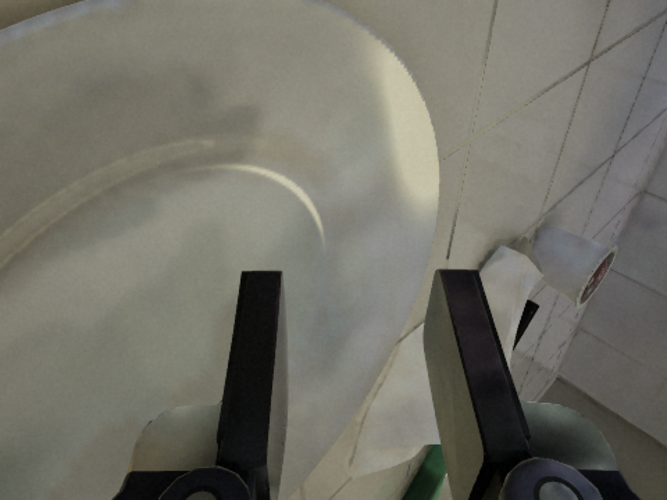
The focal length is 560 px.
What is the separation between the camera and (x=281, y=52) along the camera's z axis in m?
0.117

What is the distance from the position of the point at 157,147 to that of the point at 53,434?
3.24 inches

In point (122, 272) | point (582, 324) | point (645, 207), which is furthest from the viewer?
point (582, 324)

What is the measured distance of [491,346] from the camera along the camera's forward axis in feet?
0.283

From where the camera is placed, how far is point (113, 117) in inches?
3.92

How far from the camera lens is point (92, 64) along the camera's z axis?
0.089m

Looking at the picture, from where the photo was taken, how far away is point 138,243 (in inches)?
5.22

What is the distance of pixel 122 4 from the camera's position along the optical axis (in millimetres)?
86

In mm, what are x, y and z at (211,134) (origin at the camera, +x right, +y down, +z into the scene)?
(-27, -26, 124)

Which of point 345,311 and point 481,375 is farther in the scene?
point 345,311

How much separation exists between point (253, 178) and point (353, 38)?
0.045m

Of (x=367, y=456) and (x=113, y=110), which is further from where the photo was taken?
(x=367, y=456)

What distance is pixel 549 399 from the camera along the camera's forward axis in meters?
0.868

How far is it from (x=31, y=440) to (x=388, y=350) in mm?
140

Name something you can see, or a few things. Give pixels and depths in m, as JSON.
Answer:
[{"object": "small white container", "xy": [567, 259], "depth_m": 0.375}]

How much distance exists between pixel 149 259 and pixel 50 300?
0.080 ft

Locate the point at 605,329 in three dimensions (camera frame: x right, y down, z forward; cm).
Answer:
(34.2, 10.0, 71.1)

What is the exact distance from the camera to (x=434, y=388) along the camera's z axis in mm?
103
